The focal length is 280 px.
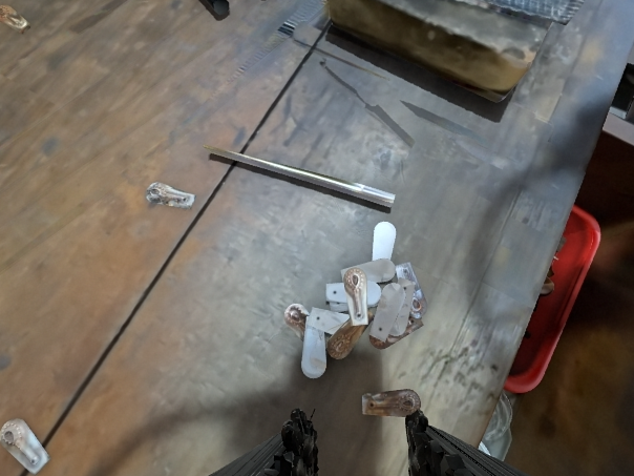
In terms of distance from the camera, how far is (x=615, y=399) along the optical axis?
19.5 centimetres

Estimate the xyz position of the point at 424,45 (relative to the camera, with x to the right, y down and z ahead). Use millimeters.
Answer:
(62, -109, 145)

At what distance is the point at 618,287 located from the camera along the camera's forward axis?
229 millimetres

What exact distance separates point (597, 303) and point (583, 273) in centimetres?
3.2

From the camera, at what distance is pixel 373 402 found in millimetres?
138

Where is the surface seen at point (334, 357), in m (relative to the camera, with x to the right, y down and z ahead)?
(0.010, 0.057, 0.140)

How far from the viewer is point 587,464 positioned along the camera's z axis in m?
0.20

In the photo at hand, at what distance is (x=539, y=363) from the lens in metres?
0.26

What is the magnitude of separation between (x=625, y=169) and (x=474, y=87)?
0.618ft

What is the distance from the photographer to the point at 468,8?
130 millimetres

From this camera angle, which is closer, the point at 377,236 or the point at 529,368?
the point at 377,236

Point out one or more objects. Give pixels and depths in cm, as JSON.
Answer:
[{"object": "small tapered tag", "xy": [35, 461], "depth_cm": 15.5}]

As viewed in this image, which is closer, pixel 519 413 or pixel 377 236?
pixel 377 236

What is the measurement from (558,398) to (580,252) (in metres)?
0.15

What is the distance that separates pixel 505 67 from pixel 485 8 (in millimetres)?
33

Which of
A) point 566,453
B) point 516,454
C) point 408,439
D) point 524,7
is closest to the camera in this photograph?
point 408,439

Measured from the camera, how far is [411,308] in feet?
0.46

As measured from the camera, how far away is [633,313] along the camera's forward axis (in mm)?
207
